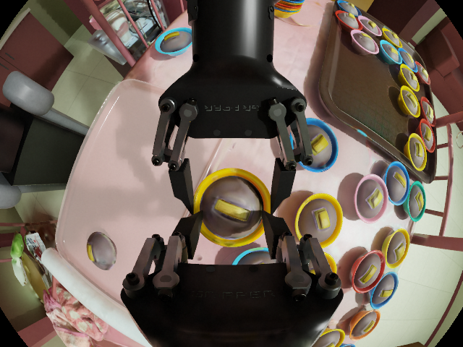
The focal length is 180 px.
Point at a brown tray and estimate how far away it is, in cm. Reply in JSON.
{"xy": [351, 82], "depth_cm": 27.1}
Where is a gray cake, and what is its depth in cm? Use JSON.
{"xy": [229, 206], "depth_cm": 15.4}
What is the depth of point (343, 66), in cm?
27.6
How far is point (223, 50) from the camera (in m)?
0.076
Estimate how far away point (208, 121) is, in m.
0.110
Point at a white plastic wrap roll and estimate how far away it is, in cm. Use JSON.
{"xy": [128, 325], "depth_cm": 18.6}
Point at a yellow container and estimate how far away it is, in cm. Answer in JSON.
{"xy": [197, 196], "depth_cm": 17.4}
